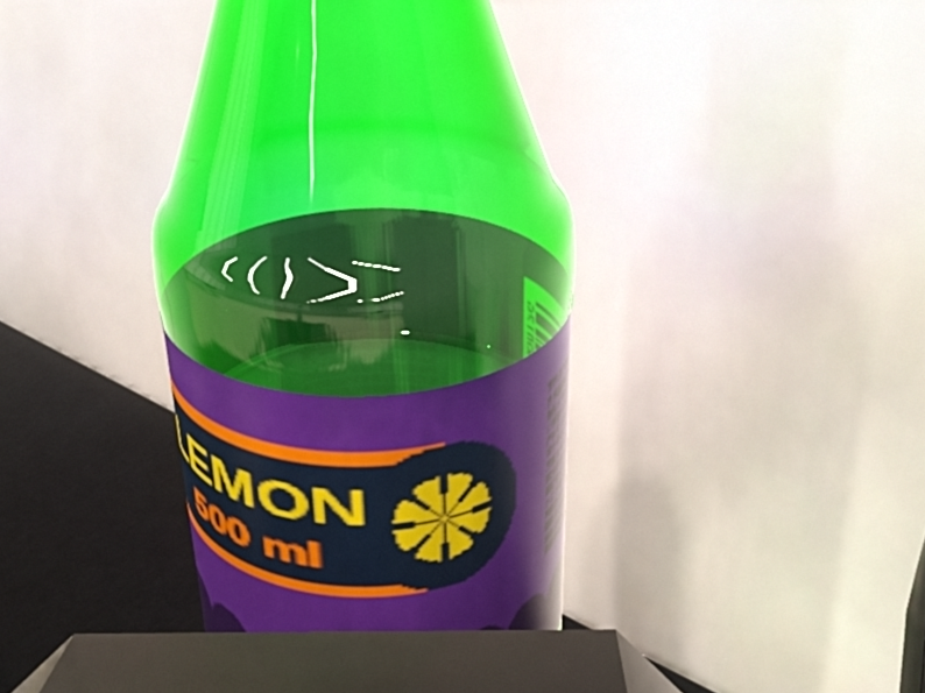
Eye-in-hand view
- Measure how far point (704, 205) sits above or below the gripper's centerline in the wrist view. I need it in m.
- 0.004 m up
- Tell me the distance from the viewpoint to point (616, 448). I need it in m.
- around 0.359 m
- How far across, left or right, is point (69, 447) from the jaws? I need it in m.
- 0.130 m to the left
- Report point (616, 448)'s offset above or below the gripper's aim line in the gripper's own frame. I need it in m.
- 0.062 m down
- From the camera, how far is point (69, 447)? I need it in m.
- around 0.465 m
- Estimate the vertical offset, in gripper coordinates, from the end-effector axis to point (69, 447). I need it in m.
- 0.097 m down
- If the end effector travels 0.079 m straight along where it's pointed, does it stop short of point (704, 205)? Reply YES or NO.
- YES
